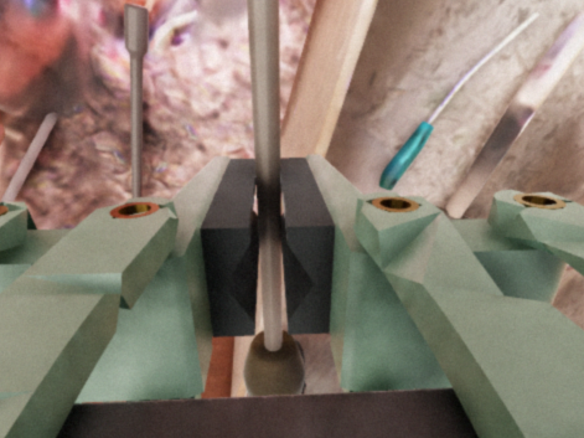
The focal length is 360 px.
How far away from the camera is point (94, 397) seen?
0.050m

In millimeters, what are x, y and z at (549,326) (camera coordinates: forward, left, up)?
(24, -18, -7)

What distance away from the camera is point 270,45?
0.233ft

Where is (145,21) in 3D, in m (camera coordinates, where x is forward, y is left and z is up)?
(0.280, 0.112, 0.149)

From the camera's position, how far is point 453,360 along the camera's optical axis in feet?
0.080

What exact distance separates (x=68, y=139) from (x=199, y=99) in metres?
0.130

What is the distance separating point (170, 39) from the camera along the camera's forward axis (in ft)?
1.000

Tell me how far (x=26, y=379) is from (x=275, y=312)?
9.3cm

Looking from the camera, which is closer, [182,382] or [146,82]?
[182,382]

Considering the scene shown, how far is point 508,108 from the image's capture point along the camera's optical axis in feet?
1.407

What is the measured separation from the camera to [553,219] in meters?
0.043

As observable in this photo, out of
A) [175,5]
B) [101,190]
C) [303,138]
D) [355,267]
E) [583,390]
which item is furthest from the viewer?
[101,190]

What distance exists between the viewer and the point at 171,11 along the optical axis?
0.298 metres

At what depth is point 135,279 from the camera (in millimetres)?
34

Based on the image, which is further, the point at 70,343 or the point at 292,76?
the point at 292,76

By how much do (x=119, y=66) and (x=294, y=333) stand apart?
32.5 cm

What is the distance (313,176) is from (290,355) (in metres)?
0.067
